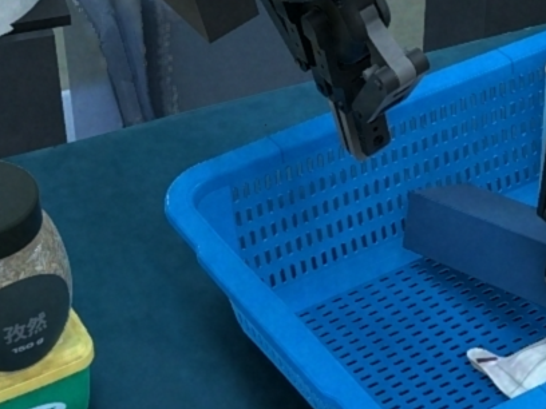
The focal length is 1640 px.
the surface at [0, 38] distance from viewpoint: 126.9 centimetres
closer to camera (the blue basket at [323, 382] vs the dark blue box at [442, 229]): The blue basket
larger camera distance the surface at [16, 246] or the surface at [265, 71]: The surface at [265, 71]
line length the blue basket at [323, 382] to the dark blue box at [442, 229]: 21.0 centimetres
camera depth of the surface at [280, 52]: 137.9 centimetres
